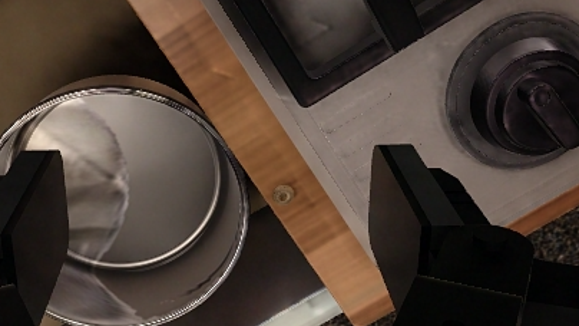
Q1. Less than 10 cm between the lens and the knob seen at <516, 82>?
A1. no

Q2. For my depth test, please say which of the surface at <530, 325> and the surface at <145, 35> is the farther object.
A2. the surface at <145, 35>

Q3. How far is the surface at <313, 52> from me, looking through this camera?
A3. 23.0 cm

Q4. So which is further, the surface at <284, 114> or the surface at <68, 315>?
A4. the surface at <68, 315>

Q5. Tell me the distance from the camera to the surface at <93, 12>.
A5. 32.2 cm

